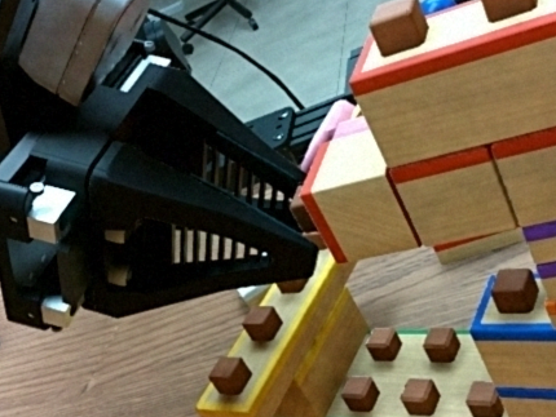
**Report the point-to-point distance between point (120, 309) and the wooden block seen at (334, 196). Give it in inches.**
3.6 in

**Find the distance between the wooden block seen at (334, 196) and the camera. Give it in inches.**
10.1 in

**Between point (223, 391) and point (457, 318), what's the distance? Give it in inches.**
5.5 in

**I'm wondering how far point (219, 220) is from point (91, 402). Give it in inches.**
11.6 in

**Is it the case that point (265, 372) is closer to the camera than point (120, 309)? Return a boolean.**
False

**Which of these two is further from the camera: point (154, 132), point (457, 318)?**
Point (457, 318)

